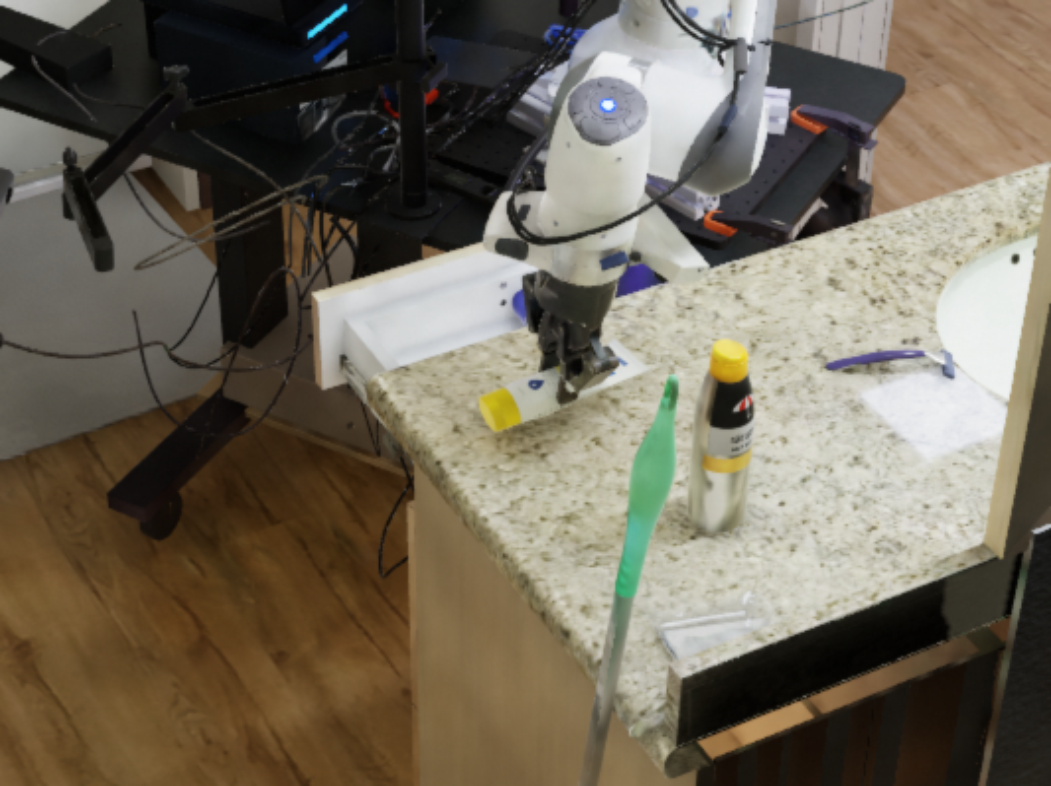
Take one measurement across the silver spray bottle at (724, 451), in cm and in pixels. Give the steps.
Physical span ≈ 5.4 cm
Edges: (690, 449), (751, 453)
Span in the image = √((751 - 690)² + (453 - 449)²) = 61 px
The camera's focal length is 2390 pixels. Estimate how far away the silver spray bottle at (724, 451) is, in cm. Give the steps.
Distance = focal length · physical span / span in the image = 2390 · 5.4 / 61 = 211.6 cm
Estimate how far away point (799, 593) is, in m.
2.104
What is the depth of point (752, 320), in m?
2.423
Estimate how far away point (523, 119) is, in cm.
289.5
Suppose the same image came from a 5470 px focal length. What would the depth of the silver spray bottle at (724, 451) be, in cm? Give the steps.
Distance = focal length · physical span / span in the image = 5470 · 5.4 / 61 = 484.2 cm
